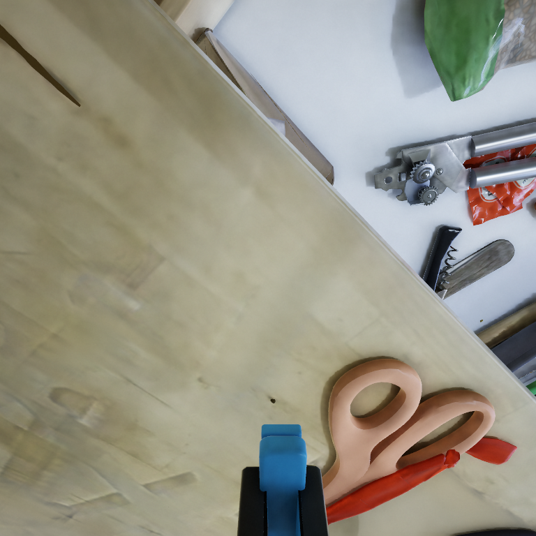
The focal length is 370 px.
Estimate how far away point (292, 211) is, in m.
0.148
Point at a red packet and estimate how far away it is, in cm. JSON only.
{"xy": [490, 209], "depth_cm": 34.2}
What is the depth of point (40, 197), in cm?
14.5
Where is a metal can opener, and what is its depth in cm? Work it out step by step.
Position in the image: (424, 188)
Edges: (452, 139), (463, 191)
Apparent size = √((463 − 452)² + (191 − 139)²) = 53 px
Physical size ≈ 4.7 cm
Distance = focal length × physical size / apparent size = 370 × 4.7 / 53 = 32.8 cm
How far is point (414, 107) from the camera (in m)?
0.306
